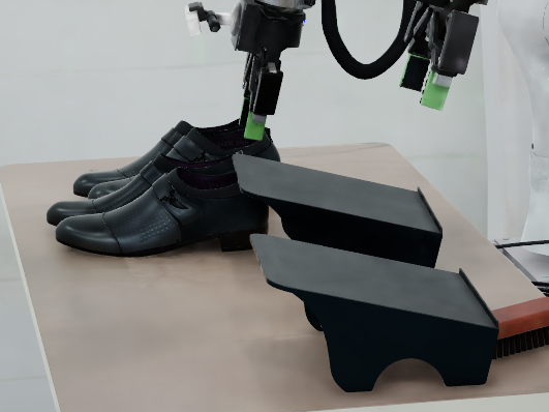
So how far away from us is the spot at pixel <325, 123> in this picture? -> Along the camera's viewing axis, the spot at pixel <325, 123> is 4.66 meters out.
Estimate the distance between the camera and the shoe brush at <527, 332>. -> Along the camera's viewing axis, the shoe brush at <527, 332> is 2.60 meters out.
The black stand at <439, 313> is how far from the camera? -> In camera coordinates, the black stand at <439, 313> has a depth of 2.49 meters.
what depth is the spot at pixel <544, 358> at -> From the lens, the spot at pixel <544, 358> is about 2.57 meters away.
Report the depth value at the spot at pixel <421, 199>. -> The camera's distance to the spot at pixel <421, 199> comes out to 3.02 meters.
Can you tell how far the spot at pixel <203, 206> is from the camera? -> The distance from the camera to the spot at pixel <203, 206> is 3.01 meters.
